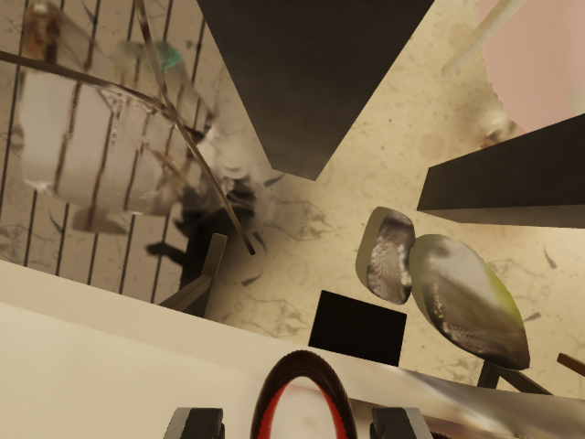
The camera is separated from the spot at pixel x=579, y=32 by 0.556 m.
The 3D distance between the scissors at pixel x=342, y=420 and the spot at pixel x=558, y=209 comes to 0.517 m.
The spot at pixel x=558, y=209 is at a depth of 0.427 m.
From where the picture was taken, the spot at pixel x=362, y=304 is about 0.875 m away.
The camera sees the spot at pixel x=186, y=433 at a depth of 0.083 m.
